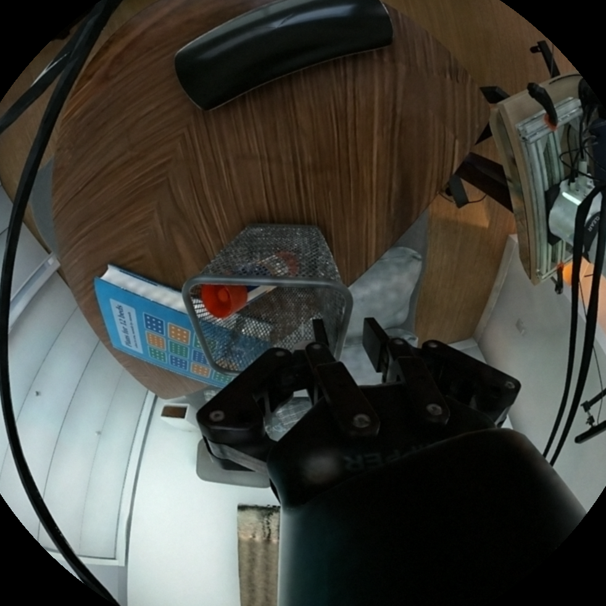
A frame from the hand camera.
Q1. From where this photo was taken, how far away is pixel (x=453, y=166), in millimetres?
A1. About 166mm.

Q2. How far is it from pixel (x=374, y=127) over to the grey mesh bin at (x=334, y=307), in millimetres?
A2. Straight line: 145mm.

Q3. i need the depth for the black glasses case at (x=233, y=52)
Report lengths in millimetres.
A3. Close to 93mm.

